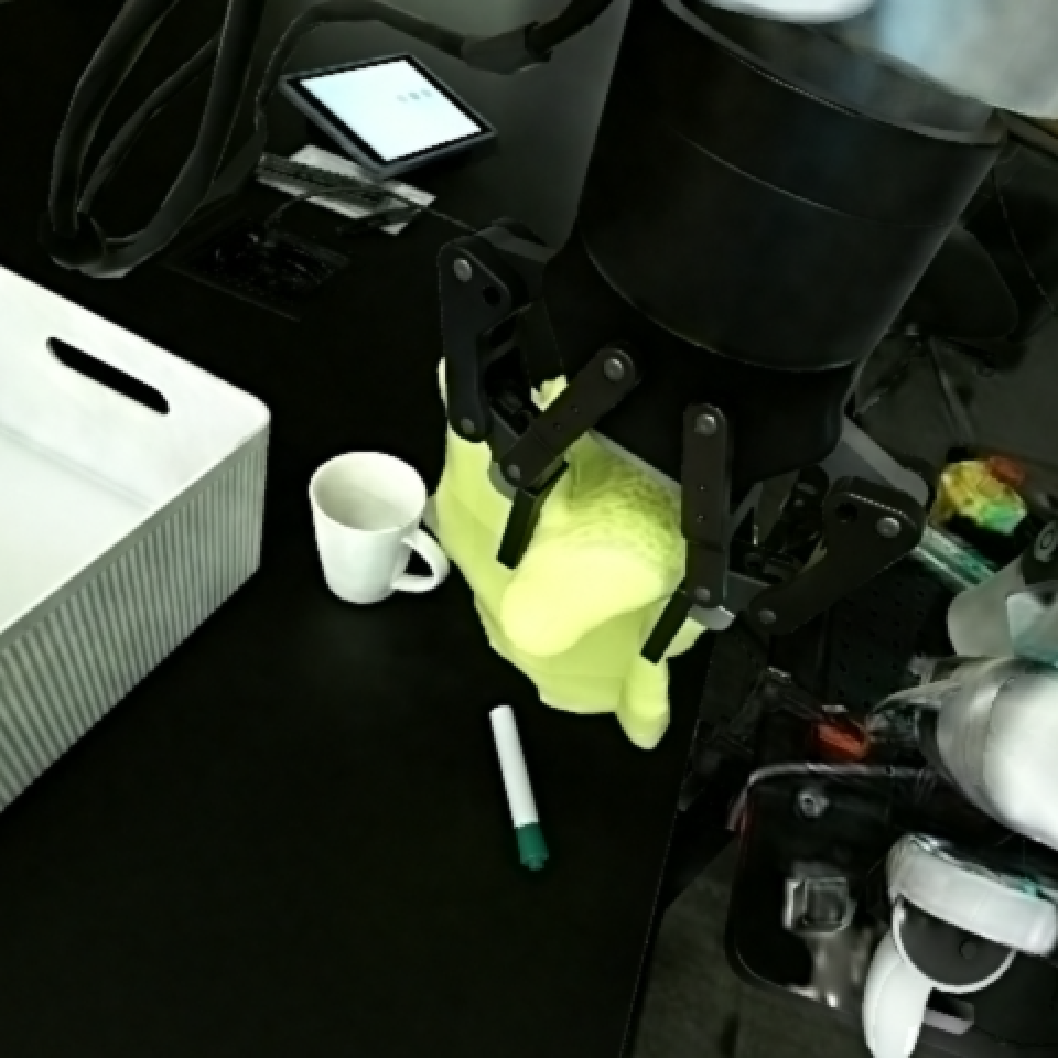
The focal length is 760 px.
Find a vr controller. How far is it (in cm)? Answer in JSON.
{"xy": [968, 948], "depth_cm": 41.3}
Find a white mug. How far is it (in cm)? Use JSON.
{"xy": [347, 503], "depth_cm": 61.2}
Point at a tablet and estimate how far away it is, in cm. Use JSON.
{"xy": [408, 113], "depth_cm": 110.6}
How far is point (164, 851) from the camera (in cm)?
47.4
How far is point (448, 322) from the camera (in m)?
0.204
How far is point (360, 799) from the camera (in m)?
0.527
